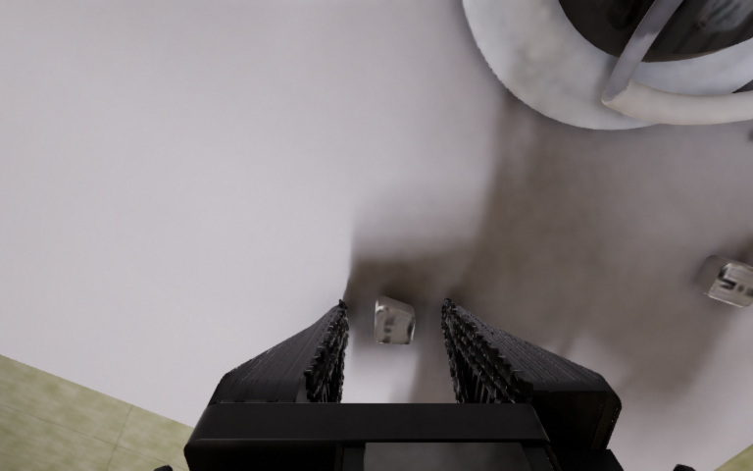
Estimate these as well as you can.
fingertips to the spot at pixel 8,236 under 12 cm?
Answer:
No.
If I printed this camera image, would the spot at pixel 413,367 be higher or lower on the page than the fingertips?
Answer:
Lower.
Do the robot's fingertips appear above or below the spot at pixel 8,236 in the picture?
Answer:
Below.
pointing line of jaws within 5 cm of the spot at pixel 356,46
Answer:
No.
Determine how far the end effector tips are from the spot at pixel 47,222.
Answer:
About 15.1 cm.
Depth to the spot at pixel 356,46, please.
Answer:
About 11.7 cm.
